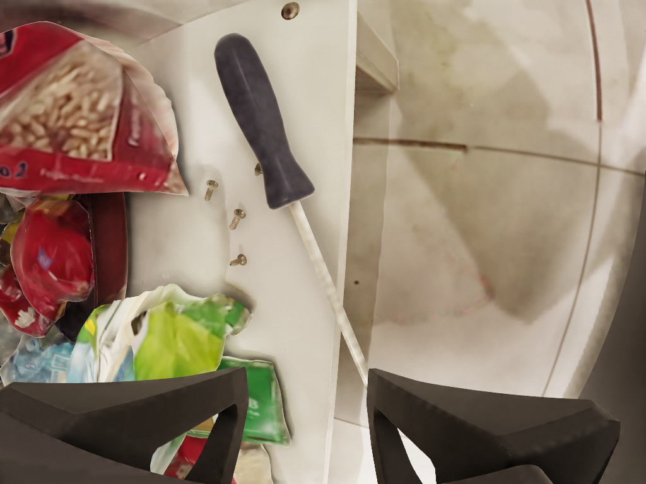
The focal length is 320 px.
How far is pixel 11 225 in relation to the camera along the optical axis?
1.021 ft

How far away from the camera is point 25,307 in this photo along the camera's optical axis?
249 millimetres

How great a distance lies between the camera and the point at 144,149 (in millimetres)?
171

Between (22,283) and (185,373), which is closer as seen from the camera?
(185,373)

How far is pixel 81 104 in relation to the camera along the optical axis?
129 millimetres

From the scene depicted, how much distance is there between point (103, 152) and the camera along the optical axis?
0.507 feet

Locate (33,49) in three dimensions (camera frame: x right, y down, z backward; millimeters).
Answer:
(-158, -105, -99)

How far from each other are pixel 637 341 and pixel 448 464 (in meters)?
0.283

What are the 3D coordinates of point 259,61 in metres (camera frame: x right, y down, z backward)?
(-0.034, -0.096, -0.148)

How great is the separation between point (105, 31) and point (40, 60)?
0.268 feet

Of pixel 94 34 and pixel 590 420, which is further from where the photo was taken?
pixel 94 34

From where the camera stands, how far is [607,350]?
0.697 feet

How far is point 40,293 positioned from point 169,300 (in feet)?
0.640

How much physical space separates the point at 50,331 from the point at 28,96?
14.25 inches

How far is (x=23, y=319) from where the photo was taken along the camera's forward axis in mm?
245

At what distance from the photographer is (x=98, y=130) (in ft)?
0.469

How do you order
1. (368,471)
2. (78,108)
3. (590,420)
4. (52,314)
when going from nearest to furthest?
1. (590,420)
2. (78,108)
3. (52,314)
4. (368,471)
